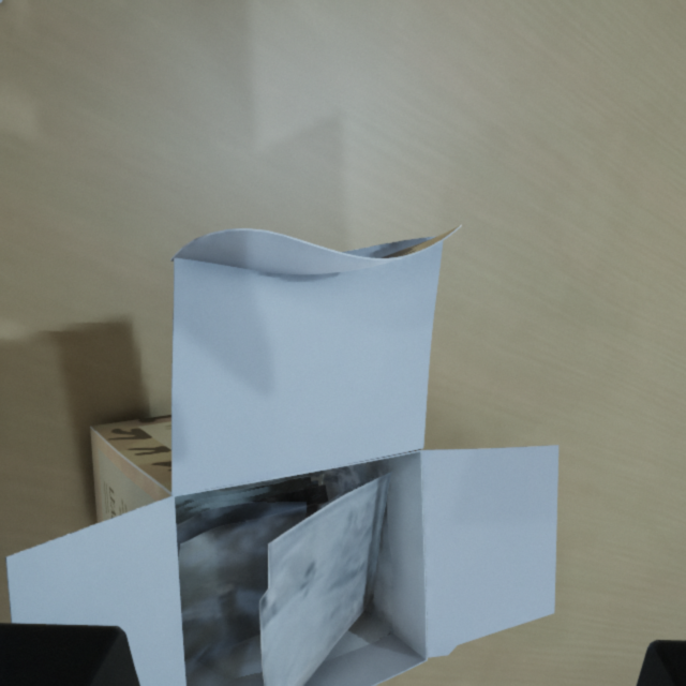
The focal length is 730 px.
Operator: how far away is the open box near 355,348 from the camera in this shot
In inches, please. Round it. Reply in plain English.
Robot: 8 inches or so.
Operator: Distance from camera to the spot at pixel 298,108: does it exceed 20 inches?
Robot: No
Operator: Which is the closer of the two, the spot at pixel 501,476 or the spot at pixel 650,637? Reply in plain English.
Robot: The spot at pixel 501,476 is closer to the camera.
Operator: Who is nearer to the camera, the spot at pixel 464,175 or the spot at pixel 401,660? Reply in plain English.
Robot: Closer: the spot at pixel 401,660
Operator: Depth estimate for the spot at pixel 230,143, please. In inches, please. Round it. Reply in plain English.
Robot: 12 inches or so.
